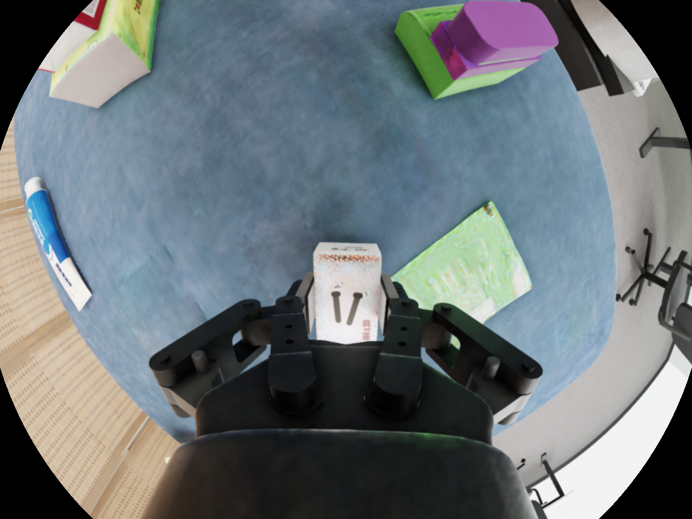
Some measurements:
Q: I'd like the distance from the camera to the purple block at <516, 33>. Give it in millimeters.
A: 63 millimeters
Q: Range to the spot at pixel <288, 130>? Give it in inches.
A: 6.0 inches
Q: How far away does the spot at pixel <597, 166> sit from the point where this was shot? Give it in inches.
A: 5.8 inches
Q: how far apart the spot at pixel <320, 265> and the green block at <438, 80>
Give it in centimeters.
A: 13.8 centimeters
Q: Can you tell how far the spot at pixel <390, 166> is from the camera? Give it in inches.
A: 6.3 inches
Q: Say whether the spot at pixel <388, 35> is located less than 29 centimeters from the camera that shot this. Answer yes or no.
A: yes
